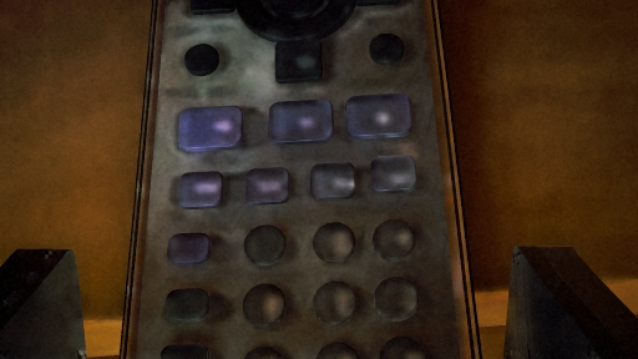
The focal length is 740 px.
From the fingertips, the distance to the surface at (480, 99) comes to 6 cm.
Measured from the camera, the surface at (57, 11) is 15 cm away.
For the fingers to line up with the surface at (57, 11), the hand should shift 5 cm left.
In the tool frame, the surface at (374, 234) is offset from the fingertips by 1 cm right, 1 cm up and 1 cm forward.
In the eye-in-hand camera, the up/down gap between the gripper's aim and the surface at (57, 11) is 3 cm up.
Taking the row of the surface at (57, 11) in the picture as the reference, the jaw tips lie below it.
